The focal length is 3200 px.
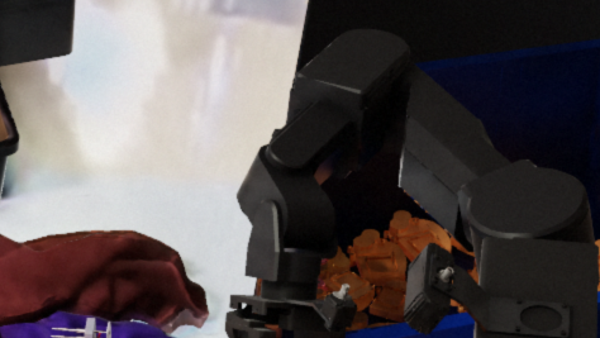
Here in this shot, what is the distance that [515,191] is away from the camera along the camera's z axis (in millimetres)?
3165

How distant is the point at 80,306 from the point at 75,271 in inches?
1.66

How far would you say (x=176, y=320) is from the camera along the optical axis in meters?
3.55

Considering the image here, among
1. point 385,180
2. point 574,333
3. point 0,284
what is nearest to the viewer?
point 574,333

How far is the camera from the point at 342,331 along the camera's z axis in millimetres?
3212

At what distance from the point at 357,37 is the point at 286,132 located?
0.23 meters

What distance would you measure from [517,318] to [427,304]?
0.10 meters

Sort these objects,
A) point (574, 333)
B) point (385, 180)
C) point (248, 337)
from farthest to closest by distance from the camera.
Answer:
point (385, 180) → point (248, 337) → point (574, 333)

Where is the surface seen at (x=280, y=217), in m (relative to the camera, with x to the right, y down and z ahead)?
(-0.020, 0.048, 3.177)

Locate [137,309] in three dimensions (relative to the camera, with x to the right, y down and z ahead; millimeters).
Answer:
(-182, 157, 3573)

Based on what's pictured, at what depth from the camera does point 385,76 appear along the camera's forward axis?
3.38 metres

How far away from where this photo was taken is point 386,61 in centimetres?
340.0

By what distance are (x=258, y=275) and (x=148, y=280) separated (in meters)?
0.41

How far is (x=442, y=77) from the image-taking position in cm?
464.1

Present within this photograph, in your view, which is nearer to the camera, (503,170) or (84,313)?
(503,170)

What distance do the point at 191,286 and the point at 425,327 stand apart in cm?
68.8

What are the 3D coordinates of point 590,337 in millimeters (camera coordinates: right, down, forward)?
(270, 156, 2968)

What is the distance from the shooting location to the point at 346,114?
3.34 meters

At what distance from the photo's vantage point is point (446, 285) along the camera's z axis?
2948 mm

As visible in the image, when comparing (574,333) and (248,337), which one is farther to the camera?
(248,337)

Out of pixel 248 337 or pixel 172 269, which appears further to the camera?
pixel 172 269

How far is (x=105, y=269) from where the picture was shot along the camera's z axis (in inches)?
140.62

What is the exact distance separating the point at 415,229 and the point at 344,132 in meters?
1.41
